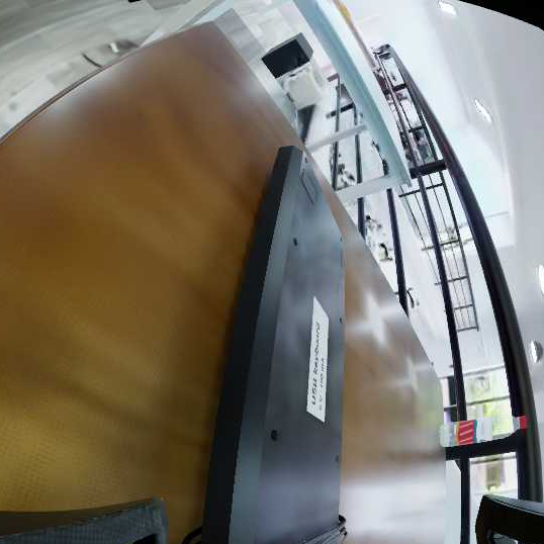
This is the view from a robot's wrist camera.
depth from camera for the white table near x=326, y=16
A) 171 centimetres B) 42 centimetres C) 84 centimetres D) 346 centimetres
C)
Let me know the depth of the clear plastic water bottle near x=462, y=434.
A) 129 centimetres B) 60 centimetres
B)
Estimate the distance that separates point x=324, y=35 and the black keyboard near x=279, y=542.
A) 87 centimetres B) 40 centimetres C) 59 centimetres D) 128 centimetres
D)
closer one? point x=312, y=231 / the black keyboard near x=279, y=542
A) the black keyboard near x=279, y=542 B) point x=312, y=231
A)
